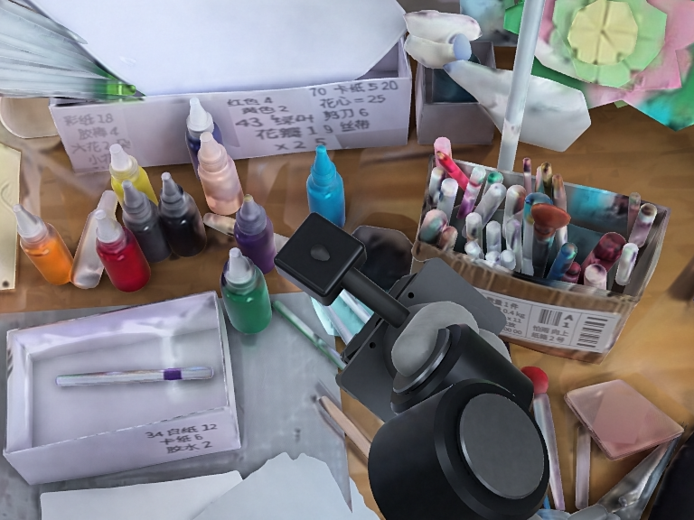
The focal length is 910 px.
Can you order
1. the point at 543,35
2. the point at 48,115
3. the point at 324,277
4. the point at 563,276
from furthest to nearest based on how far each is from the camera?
the point at 48,115
the point at 543,35
the point at 563,276
the point at 324,277

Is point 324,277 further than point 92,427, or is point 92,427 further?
point 92,427

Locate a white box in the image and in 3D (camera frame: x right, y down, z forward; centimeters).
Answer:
[116, 341], at (-19.2, 6.8, 75.2)

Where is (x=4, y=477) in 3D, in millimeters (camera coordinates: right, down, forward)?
(-271, 172, 711)

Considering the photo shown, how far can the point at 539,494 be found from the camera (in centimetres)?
39.3

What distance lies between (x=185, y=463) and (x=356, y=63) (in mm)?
365

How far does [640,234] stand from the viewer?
2.219 ft

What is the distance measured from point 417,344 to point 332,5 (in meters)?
0.411

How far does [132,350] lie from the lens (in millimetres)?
756

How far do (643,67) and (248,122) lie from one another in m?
0.337

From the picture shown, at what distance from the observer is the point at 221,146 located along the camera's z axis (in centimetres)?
77.0

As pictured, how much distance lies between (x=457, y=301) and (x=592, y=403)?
0.245m

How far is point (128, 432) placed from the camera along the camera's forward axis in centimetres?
66.8

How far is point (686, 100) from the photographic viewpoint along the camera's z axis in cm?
75.0

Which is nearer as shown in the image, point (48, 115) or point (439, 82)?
point (439, 82)

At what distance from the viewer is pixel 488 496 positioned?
1.235ft

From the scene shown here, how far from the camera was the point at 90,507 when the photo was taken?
0.692m

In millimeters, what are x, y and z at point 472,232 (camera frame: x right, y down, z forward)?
(93, -20, 677)

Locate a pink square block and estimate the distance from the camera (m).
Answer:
(634, 431), 0.705 m
